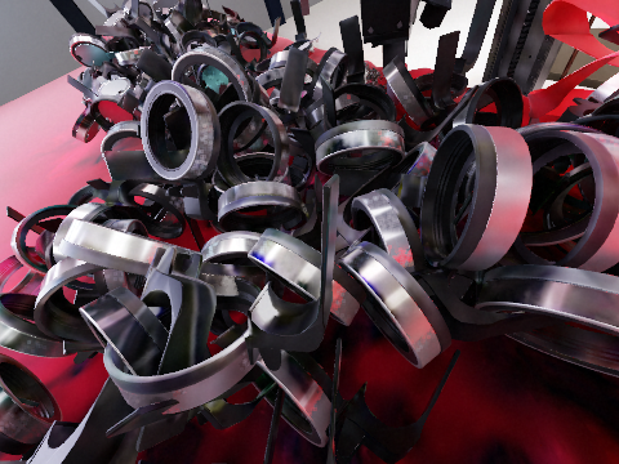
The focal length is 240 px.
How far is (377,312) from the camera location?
0.170 meters

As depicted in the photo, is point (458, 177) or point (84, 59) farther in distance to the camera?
point (84, 59)

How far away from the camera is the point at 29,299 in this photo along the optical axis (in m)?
0.224

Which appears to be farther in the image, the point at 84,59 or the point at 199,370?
the point at 84,59

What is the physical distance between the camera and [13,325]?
0.585ft

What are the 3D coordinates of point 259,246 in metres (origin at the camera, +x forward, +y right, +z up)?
(0.128, -0.026, -0.008)

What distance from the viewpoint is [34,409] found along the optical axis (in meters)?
0.201

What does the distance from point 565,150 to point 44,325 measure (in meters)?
0.289

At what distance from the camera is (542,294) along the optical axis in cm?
9.3

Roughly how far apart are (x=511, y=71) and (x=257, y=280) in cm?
87.1

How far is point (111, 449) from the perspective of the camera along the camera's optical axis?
0.398 ft

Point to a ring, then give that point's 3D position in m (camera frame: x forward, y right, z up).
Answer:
(196,99), at (0.171, -0.078, 0.093)

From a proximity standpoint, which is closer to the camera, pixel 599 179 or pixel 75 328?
pixel 599 179

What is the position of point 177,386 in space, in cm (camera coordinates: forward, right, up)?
(9.2, -5.0, -5.8)

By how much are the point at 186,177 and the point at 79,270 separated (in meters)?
0.090

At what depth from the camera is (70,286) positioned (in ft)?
0.705

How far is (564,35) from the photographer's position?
185 millimetres
